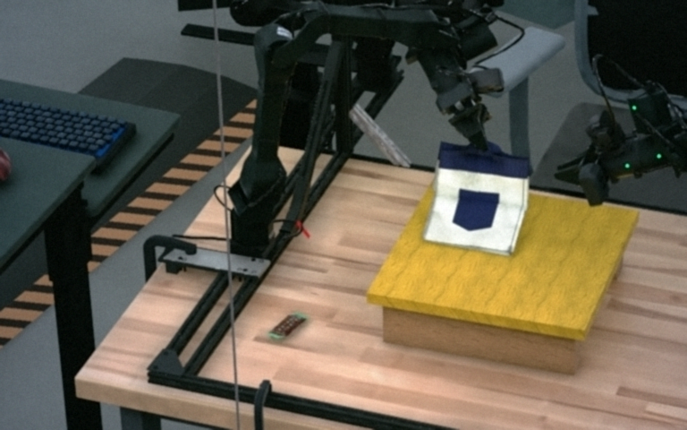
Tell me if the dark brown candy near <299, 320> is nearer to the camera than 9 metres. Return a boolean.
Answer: True
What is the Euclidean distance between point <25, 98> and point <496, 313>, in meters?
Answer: ~1.14 metres
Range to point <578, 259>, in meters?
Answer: ~4.36 metres
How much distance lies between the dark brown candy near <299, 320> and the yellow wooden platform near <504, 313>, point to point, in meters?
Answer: ~0.36 metres
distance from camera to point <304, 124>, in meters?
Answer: ~5.17 metres
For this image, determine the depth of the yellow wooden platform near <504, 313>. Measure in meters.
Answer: ~4.23 metres
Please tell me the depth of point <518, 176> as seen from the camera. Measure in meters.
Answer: ~4.40 metres
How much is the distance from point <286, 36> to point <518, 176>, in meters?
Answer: ~0.44 metres
